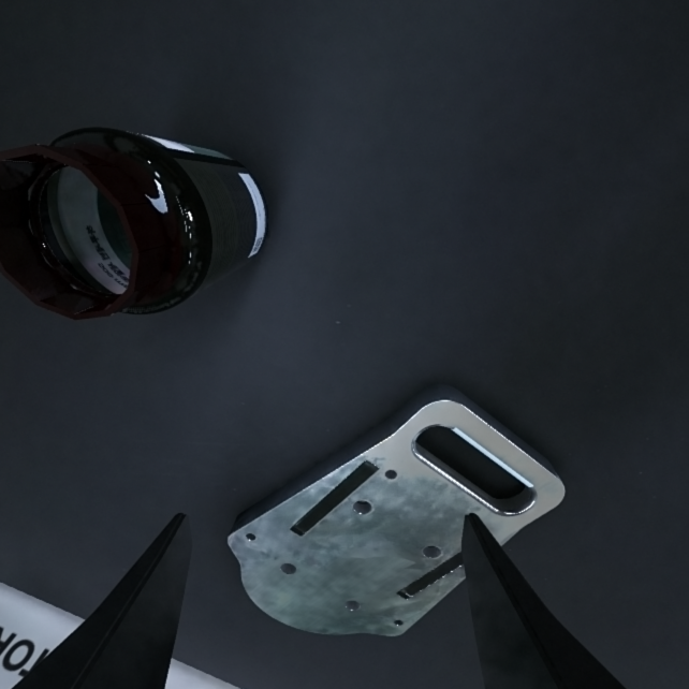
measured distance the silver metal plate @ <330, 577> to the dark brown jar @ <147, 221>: 0.31 metres.
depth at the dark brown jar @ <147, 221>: 0.11 metres.
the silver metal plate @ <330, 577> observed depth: 0.30 metres.
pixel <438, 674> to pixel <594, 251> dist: 0.45 metres.
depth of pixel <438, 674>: 0.38 metres.
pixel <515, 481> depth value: 0.27 metres.
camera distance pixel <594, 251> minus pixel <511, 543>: -0.09 metres.
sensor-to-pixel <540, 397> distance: 0.24 metres.
